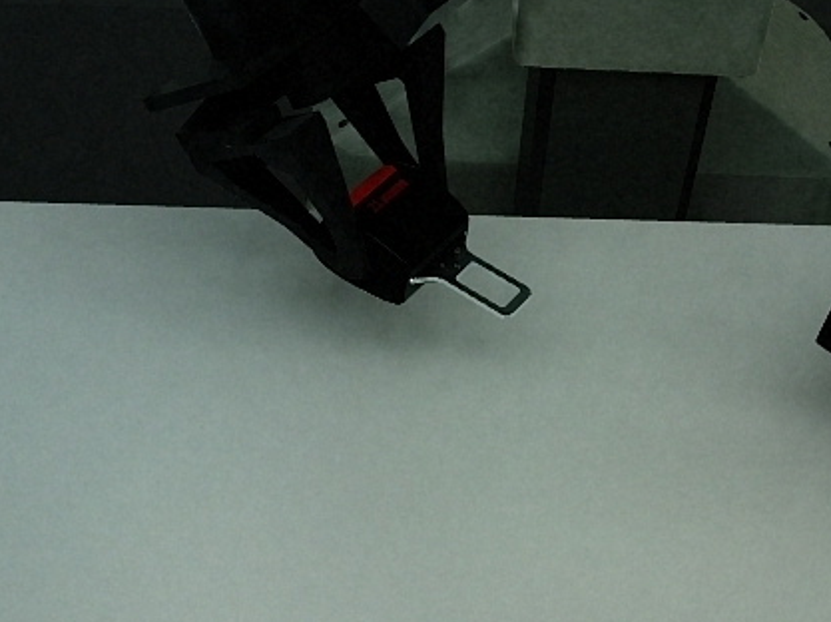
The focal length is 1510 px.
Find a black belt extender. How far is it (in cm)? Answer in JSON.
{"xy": [425, 226], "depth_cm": 59.6}
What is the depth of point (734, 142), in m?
1.289
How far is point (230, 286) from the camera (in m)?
0.690
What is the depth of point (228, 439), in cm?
62.9
